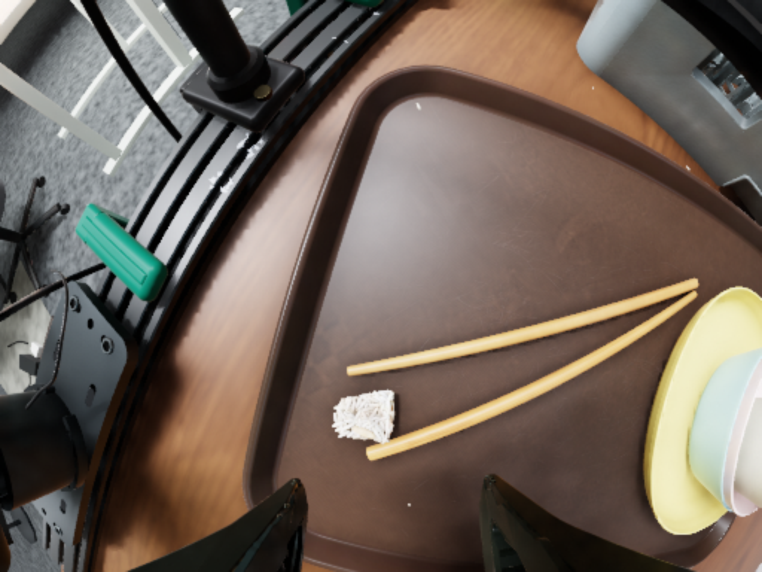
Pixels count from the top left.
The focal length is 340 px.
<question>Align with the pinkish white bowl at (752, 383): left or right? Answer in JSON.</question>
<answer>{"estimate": "right"}</answer>
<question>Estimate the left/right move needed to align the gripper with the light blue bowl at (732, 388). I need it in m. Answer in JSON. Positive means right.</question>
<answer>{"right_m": 0.213}</answer>
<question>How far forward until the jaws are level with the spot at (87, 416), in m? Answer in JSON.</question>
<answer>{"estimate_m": 0.045}</answer>
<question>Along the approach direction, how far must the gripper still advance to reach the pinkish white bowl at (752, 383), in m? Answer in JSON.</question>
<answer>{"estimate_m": 0.024}</answer>
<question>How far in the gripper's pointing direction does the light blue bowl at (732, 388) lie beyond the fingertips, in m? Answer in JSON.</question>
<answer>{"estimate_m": 0.037}</answer>
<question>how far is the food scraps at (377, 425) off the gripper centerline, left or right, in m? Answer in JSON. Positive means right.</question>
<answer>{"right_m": -0.005}</answer>
